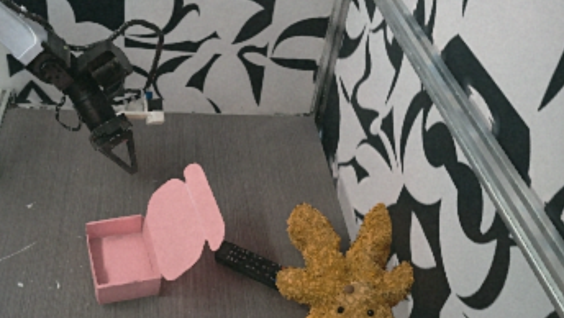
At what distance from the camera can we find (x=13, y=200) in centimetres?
115.1

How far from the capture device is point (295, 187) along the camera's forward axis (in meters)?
1.302

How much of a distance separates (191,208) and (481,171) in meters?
0.490

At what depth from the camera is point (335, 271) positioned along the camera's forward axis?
3.449 feet

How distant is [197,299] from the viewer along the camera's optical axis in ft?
3.417

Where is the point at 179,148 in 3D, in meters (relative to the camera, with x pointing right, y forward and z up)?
(-0.223, 1.346, 0.023)

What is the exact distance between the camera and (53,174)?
122.4cm

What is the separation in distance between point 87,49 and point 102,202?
0.291m

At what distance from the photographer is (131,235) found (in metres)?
1.126

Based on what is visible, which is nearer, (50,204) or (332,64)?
(50,204)

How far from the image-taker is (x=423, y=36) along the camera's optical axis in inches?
39.25

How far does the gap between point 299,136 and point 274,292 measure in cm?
46.1

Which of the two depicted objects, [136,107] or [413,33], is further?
[136,107]

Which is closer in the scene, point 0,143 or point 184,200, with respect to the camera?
point 184,200

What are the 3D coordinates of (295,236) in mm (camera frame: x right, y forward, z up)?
(24, 1135, -141)

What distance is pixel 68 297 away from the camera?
1.001 meters

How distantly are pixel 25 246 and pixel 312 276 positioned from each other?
504 millimetres
